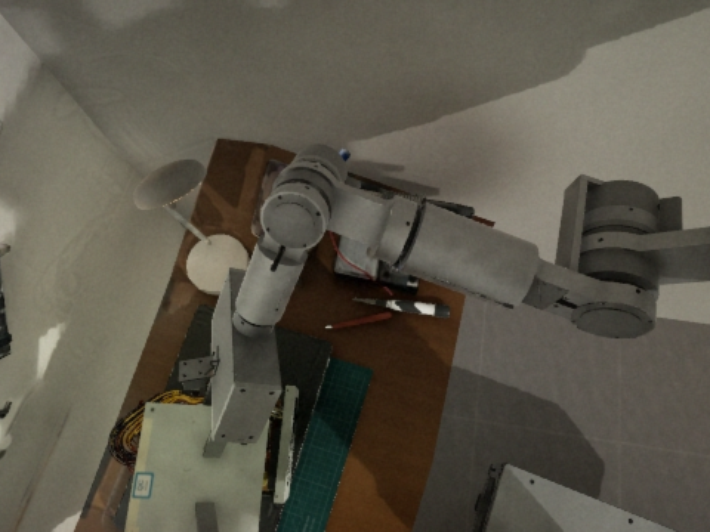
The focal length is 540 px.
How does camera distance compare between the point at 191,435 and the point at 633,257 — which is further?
the point at 191,435

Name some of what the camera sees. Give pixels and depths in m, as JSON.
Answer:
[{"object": "green cutting mat", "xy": [336, 395], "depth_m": 0.876}, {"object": "white desk lamp", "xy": [185, 175], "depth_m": 0.670}]

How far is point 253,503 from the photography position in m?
0.618

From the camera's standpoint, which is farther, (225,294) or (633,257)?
(225,294)

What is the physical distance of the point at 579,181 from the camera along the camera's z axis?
571mm

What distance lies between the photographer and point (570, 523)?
1081 millimetres

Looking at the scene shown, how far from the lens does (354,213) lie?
0.505 metres

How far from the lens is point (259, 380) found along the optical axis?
0.491m

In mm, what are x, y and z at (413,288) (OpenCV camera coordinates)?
(97, 38, 898)

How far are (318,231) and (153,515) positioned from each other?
0.390m

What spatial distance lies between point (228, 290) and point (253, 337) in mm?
74

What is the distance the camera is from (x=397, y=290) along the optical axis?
922mm

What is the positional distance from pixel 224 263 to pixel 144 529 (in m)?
0.448

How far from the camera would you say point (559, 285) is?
0.496 m

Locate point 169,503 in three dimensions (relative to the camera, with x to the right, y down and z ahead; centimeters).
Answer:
(-20.8, 26.6, 61.3)

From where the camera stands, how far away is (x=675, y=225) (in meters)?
0.529

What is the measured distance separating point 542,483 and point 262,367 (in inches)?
33.16

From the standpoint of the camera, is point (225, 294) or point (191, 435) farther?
point (191, 435)
